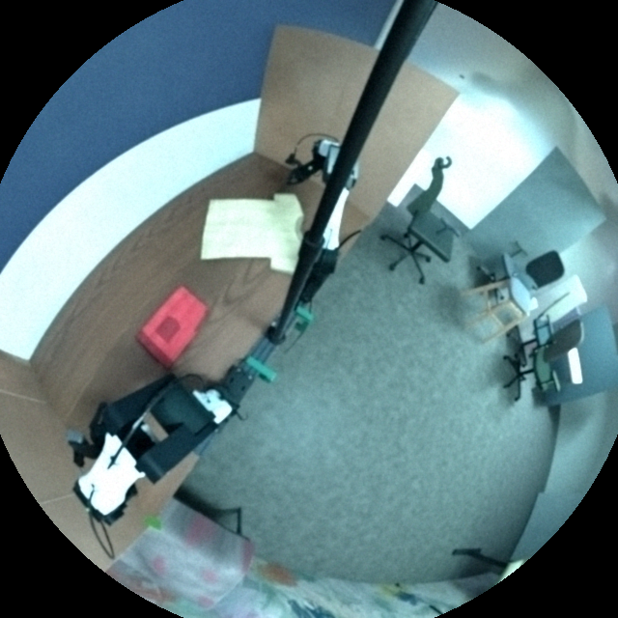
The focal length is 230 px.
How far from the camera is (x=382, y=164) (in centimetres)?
83.6

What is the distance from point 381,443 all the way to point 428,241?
1.57 m

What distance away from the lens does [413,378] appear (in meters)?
1.64

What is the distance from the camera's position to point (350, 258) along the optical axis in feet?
6.30

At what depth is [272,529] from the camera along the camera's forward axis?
38.41 inches

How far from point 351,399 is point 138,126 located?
181.0 centimetres

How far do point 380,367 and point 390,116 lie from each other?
1.55m

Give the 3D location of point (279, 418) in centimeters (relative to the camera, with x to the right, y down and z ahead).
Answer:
(-18.2, 67.6, 130.1)

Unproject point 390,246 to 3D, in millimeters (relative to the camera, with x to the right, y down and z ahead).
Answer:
(809, -618, 2125)

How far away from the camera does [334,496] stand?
3.806 ft

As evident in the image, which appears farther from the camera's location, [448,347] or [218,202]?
[448,347]

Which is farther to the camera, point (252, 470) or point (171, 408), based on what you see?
point (252, 470)

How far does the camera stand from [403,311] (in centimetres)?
185.5

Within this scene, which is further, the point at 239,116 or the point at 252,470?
the point at 252,470

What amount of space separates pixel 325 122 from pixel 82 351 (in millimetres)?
1350

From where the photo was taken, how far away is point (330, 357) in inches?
60.57

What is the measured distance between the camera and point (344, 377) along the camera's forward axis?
4.950 feet

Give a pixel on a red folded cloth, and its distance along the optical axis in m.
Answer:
(181,313), 0.664 m
